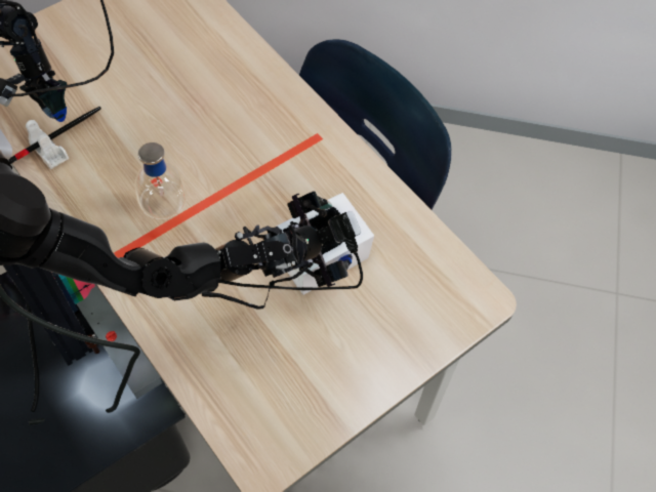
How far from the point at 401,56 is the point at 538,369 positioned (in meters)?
0.993

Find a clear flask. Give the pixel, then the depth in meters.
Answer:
(164, 188), 1.477 meters

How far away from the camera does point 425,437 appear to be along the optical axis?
2.076 meters

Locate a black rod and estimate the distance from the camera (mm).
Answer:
[64, 128], 1627 mm

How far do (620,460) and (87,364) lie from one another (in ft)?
4.417

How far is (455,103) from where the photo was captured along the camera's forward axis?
8.272ft

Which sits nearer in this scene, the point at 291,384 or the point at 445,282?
the point at 291,384

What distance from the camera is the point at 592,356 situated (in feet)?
7.215

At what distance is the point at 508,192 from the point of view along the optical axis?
8.092 feet

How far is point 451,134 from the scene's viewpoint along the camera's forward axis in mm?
2573

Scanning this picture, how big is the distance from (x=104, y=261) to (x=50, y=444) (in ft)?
2.136

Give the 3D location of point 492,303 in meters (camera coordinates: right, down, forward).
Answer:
(0.302, 0.106, 1.472)

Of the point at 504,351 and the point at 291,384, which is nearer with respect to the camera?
the point at 291,384

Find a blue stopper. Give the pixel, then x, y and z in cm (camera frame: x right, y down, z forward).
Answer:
[155,163], at (-30.7, -14.7, 142.5)

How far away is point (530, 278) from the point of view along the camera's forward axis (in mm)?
2317

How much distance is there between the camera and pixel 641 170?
2518 mm

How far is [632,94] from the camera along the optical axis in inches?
92.01

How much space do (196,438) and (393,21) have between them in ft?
4.166

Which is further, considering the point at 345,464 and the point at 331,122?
the point at 345,464

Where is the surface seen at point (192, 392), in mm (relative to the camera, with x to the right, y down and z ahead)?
(-233, 250, 1374)
